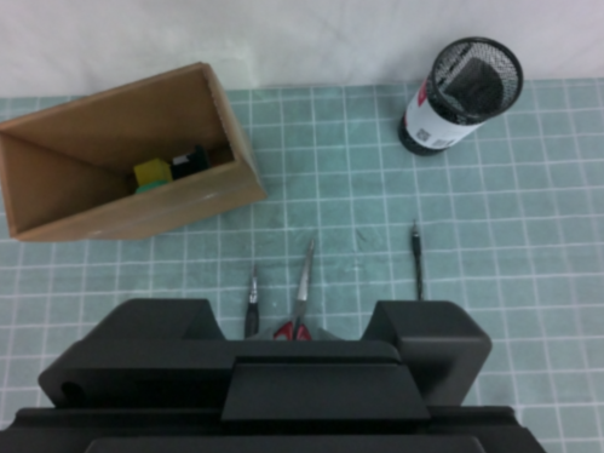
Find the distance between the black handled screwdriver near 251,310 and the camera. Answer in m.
0.27 metres
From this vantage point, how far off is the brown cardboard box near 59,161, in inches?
9 inches
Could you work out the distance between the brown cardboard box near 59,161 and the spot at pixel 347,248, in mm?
336 millimetres
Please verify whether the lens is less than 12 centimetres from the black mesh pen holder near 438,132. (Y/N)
N
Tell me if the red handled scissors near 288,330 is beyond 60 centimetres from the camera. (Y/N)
N
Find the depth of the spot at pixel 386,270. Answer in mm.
287 millimetres
